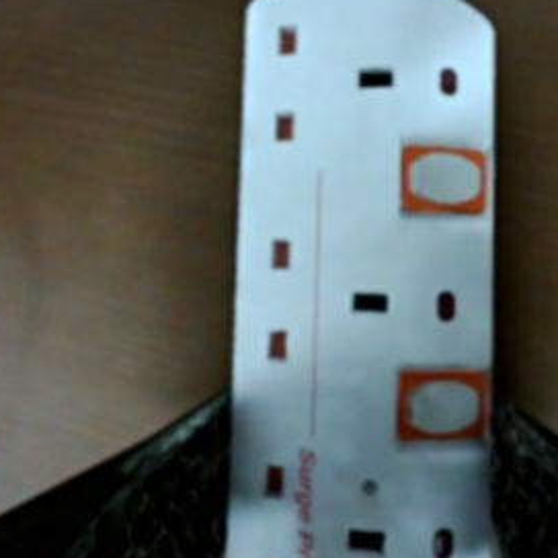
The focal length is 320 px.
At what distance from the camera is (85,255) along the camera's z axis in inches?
5.25

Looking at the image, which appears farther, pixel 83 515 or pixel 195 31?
pixel 195 31

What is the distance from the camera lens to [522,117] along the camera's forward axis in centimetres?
8.5

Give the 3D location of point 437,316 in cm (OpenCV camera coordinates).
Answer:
(3.9, 0.9, 6.9)

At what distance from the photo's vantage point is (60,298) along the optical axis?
0.447 ft

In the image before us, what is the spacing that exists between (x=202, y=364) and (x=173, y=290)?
2.8 centimetres

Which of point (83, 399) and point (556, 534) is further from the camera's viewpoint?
point (83, 399)

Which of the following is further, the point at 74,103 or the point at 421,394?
the point at 74,103

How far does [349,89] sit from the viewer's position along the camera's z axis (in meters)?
0.074

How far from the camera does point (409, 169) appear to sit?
0.071 metres

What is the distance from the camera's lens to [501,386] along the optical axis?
0.087 meters

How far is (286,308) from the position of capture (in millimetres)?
79

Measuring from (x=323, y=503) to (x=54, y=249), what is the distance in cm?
12.7

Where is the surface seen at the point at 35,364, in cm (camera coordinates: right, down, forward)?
(-8.3, 3.0, 13.9)

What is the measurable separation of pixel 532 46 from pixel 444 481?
12.7cm

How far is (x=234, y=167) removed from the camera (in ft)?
0.378

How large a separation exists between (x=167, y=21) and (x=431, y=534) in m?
0.178
